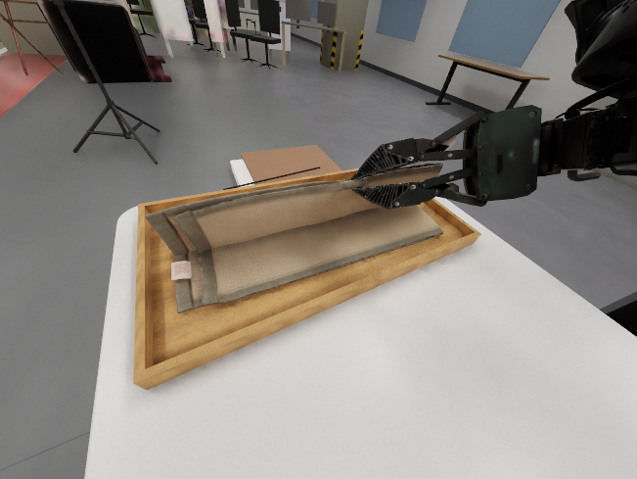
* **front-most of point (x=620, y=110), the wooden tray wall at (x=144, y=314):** point (x=620, y=110)
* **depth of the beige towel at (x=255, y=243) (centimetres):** 32.0
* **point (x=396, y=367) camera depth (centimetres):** 23.4
